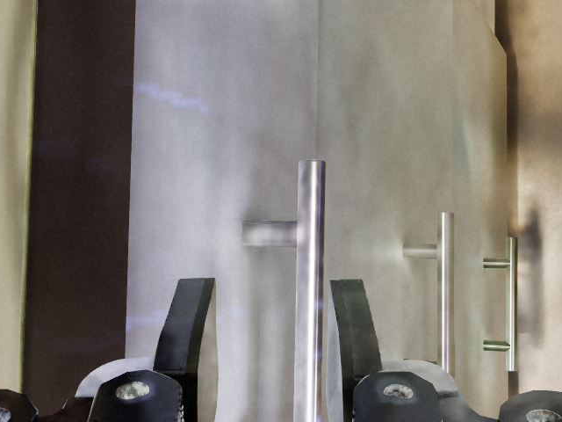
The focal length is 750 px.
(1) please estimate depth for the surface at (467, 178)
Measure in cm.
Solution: 69.1 cm
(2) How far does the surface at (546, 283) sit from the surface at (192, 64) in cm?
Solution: 83.6 cm
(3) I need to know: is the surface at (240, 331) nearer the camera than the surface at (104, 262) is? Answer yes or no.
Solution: no
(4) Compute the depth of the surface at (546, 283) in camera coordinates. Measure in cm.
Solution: 98.3 cm
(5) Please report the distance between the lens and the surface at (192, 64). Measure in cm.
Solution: 25.4 cm
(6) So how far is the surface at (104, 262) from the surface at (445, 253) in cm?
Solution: 31.8 cm
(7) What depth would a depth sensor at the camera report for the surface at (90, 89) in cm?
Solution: 19.1 cm
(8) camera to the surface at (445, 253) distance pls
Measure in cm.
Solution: 47.5 cm
